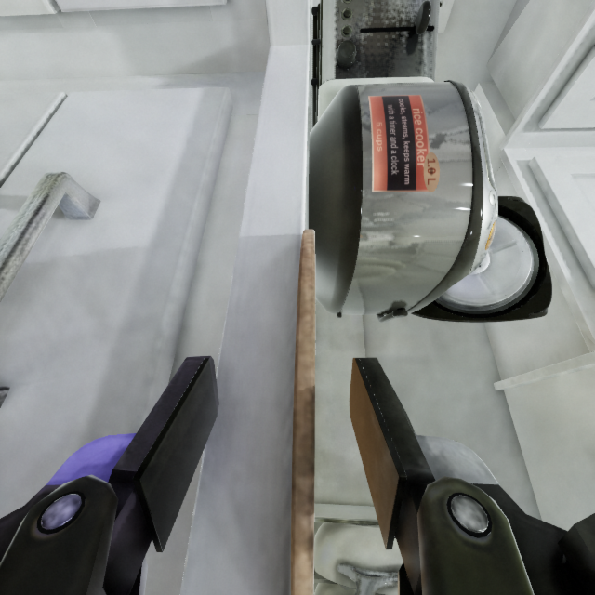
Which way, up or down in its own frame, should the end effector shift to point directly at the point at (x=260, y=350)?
In the gripper's own frame, pointing straight at the point at (x=260, y=350) requires the gripper to move down.
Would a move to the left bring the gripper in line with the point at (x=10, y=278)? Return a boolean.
true
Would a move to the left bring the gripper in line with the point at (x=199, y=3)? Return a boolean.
true
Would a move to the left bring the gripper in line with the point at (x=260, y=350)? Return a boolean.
true
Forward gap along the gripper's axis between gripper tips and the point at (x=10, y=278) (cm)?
The forward offset of the point at (x=10, y=278) from the gripper's fingertips along the tool axis is 6.5 centimeters.
